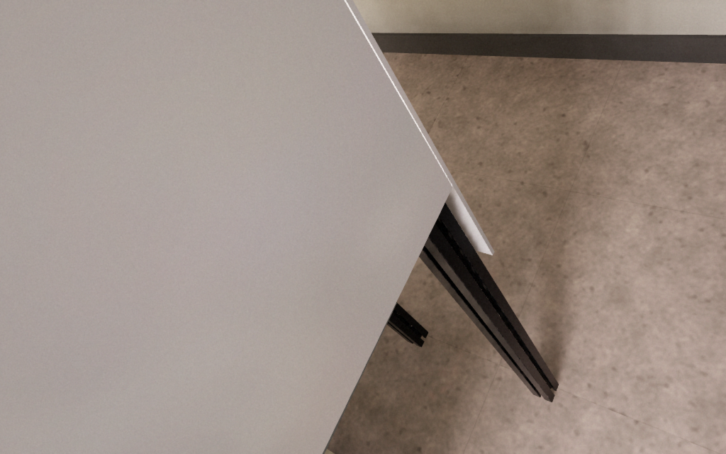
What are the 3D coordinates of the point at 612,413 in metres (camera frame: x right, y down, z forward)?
(0.474, 0.354, 0.994)

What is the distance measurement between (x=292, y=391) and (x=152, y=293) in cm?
14.8

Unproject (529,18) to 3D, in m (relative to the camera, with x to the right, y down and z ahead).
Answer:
(0.447, -0.557, 1.402)

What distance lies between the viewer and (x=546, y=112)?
1.40 m

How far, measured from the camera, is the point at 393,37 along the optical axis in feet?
5.65

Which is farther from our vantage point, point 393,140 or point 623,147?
point 623,147

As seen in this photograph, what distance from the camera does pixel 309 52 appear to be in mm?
313

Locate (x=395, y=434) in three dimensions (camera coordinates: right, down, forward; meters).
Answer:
(0.071, 0.459, 1.160)

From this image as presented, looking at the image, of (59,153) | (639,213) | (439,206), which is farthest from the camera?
(639,213)

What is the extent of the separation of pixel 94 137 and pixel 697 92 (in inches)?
54.27

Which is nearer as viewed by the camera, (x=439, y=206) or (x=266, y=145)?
(x=266, y=145)

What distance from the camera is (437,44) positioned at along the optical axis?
1652mm

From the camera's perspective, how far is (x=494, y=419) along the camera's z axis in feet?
3.55

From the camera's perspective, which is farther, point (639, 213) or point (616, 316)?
point (639, 213)

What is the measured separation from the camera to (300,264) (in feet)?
1.15

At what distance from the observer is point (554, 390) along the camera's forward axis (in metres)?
1.06

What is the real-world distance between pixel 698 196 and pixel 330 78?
3.528 ft

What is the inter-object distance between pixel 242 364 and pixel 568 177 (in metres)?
1.13

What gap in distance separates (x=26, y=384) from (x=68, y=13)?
0.516 ft

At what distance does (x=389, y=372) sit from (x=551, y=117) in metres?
0.78

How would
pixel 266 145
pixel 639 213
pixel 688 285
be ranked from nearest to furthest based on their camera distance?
1. pixel 266 145
2. pixel 688 285
3. pixel 639 213

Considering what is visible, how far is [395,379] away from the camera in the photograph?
122.2 centimetres

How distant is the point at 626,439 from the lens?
96.5 cm
